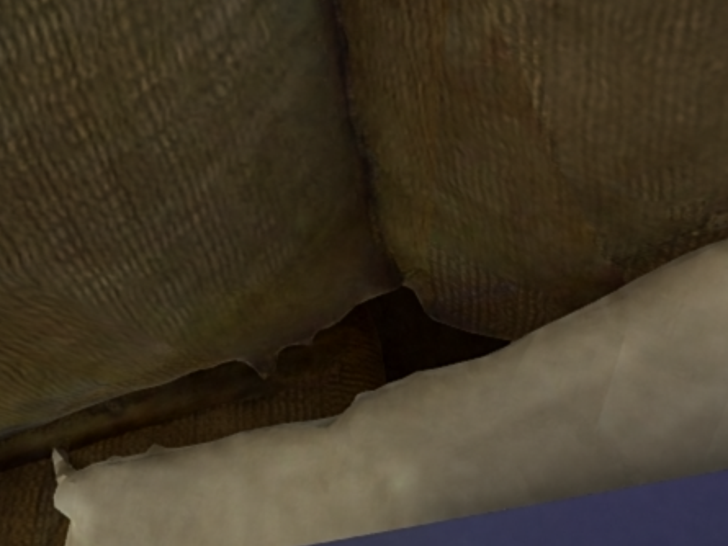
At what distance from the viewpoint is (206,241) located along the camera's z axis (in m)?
0.284

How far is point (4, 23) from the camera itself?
0.208m

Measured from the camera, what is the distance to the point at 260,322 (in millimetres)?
342

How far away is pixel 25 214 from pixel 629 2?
0.673 ft

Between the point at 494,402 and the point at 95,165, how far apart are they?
15.2cm

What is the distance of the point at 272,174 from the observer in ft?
0.928

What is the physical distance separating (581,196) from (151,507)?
7.93 inches

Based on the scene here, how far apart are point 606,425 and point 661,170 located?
0.095m

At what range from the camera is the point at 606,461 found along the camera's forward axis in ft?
0.761

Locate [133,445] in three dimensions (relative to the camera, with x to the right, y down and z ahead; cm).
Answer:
(-11.9, 8.8, 39.5)

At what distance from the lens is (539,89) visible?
0.261 meters

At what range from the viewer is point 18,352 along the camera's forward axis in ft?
0.982

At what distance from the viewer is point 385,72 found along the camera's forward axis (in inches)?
11.02

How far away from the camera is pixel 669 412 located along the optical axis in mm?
233

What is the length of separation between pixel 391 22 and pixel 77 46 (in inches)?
4.24

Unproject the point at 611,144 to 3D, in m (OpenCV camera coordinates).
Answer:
(0.088, -0.046, 0.265)

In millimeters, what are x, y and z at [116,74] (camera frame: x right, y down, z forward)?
(-76, -62, 228)
